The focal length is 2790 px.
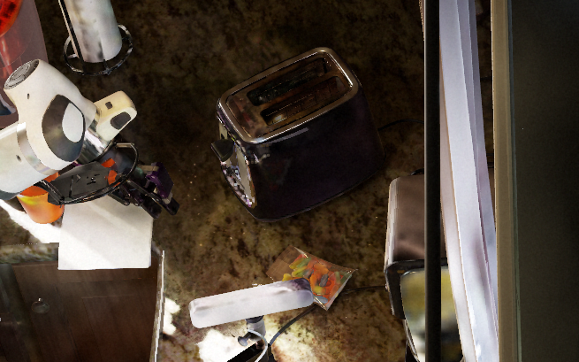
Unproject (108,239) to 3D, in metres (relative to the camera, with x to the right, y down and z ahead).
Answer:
(-0.294, 0.095, 4.523)

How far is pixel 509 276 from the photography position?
2.781 m

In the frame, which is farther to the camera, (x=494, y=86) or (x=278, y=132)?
(x=278, y=132)

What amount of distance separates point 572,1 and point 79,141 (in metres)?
1.297

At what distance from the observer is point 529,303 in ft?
9.255

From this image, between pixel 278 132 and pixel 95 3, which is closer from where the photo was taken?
pixel 278 132

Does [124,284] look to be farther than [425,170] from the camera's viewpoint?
Yes

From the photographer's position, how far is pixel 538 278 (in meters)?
2.839

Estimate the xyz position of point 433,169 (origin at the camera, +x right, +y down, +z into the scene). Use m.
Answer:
(0.144, -0.011, 2.787)

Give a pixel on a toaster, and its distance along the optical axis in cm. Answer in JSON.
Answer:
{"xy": [270, 157], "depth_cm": 438.1}

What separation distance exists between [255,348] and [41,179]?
464 millimetres

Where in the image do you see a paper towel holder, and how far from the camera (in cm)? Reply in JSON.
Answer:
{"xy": [123, 39], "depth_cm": 479.0}

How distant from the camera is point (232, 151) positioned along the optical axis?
4426mm

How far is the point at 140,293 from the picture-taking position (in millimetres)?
4646

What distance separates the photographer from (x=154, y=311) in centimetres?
468.7

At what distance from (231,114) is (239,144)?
56mm

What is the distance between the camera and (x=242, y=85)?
4.444m

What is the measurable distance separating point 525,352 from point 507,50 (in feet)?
1.186

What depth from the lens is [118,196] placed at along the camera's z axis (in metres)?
4.418
